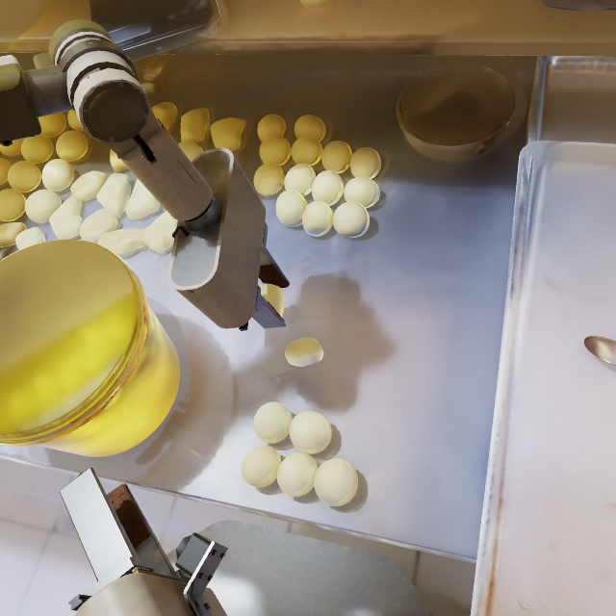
- At what distance from the camera does the yellow container at (91, 296) appear?
A: 85 centimetres B: 60 centimetres
- B
- The dough ball at (256, 474) width?
A: 13 centimetres B: 7 centimetres C: 2 centimetres D: 4 centimetres
- D
- For the dough ball at (256, 474) and the round brown container at (431, 113), which is farther from the camera?
A: the round brown container B: the dough ball
- A
- Quick check: width of the round brown container at (431, 113)?
A: 22 centimetres B: 15 centimetres C: 32 centimetres
- B
